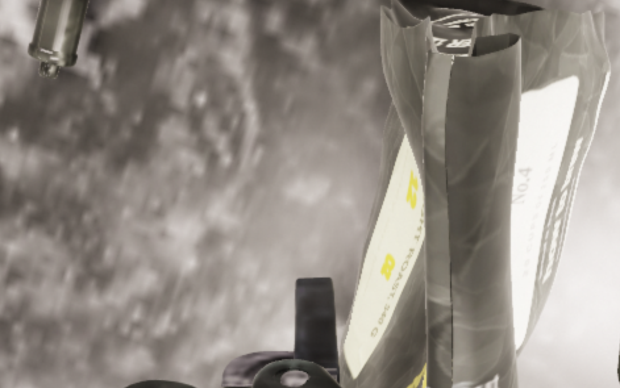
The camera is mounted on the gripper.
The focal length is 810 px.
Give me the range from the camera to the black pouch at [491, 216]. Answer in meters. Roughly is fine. Approximately 0.16 meters.
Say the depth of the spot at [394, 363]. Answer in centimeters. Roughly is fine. Looks like 21 centimeters.
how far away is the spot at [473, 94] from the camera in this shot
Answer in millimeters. Close to 146 millimeters.
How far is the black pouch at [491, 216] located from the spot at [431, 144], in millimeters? The distance is about 21 millimeters.
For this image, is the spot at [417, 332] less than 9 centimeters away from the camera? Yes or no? no
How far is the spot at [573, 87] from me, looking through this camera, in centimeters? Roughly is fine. Roughly 22 centimeters from the viewpoint.
